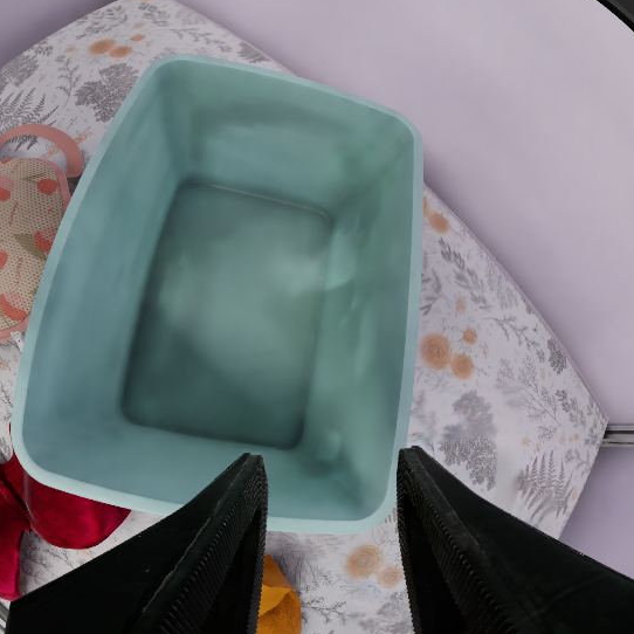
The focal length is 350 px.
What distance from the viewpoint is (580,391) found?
0.432 meters

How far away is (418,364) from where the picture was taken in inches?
14.09

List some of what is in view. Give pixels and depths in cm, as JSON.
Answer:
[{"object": "light teal plastic bin", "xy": [236, 195], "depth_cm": 33.9}]

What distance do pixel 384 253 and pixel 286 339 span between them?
13.0 centimetres

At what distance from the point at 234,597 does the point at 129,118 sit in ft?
0.809

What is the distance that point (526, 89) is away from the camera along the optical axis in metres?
0.247

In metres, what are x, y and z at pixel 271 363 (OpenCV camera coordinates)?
(-0.041, 0.041, 0.315)

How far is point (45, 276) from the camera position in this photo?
0.145 m

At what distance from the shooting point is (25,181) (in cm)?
22.7

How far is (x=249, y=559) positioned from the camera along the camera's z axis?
7.2 centimetres

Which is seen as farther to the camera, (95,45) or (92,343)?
(95,45)

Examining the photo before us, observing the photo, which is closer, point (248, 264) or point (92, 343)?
point (92, 343)

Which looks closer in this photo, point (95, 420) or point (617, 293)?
point (95, 420)

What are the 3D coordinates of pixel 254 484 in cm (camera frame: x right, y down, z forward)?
(-1.5, 4.0, 7.7)

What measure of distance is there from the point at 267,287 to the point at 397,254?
0.475 feet

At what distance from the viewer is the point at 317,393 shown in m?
0.294

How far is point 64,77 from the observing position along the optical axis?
310mm

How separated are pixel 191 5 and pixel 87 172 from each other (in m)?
0.500
